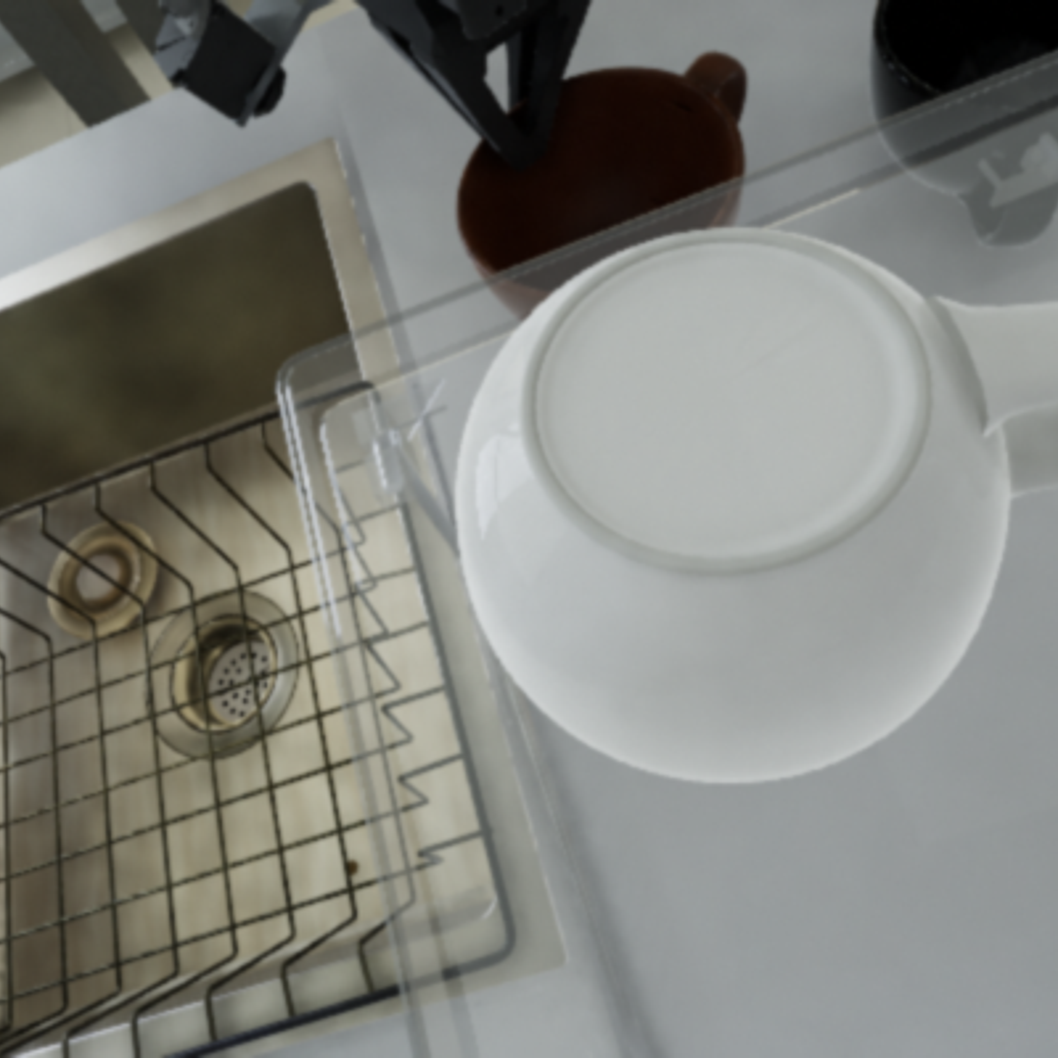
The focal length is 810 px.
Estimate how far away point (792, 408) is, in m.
0.12
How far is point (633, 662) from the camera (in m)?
0.12
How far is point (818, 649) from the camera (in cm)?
11.3
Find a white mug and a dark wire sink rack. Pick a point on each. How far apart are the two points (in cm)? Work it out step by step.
White mug: at (675, 501), depth ≈ 11.5 cm
Dark wire sink rack: at (133, 1027), depth ≈ 29.9 cm
Difference in the image plane ≈ 24.3 cm
Depth difference = 29.9 − 11.5 = 18.4 cm
Total distance = √(difference in the image plane² + depth difference²) = √(24.3² + 18.4²) = 30.5 cm
